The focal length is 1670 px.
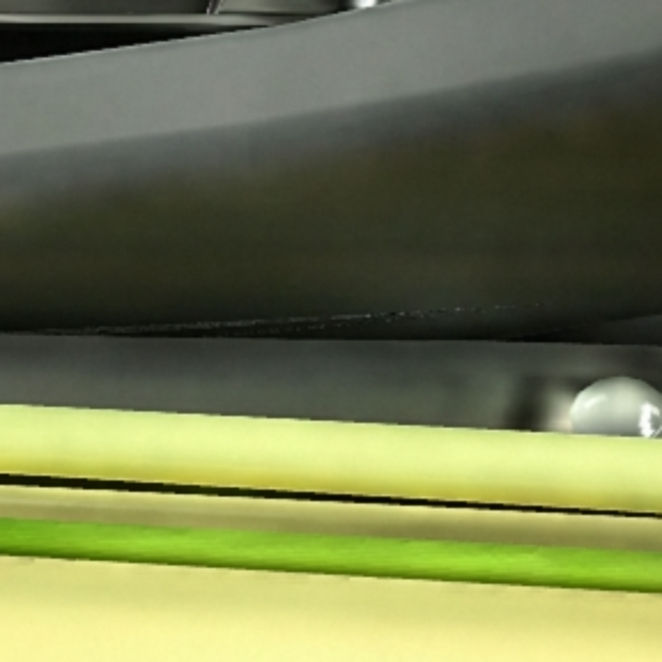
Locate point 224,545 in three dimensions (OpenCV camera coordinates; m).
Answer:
(-0.008, 0.016, 0.124)

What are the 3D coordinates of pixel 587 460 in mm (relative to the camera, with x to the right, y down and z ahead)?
(18, 9, 116)

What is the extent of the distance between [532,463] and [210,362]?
36 mm

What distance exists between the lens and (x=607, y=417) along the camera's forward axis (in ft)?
0.425

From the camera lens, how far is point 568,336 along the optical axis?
139 mm

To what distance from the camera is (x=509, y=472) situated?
0.382 ft

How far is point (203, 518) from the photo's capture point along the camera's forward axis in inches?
5.08

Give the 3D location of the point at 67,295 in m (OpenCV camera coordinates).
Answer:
(-0.022, -0.003, 0.142)

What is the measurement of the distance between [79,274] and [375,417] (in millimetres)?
28

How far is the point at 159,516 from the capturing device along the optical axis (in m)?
0.130

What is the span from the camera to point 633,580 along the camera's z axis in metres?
0.118

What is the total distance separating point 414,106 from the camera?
12.6 centimetres

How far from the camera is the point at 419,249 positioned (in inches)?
5.23

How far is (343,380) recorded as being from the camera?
13.8 centimetres
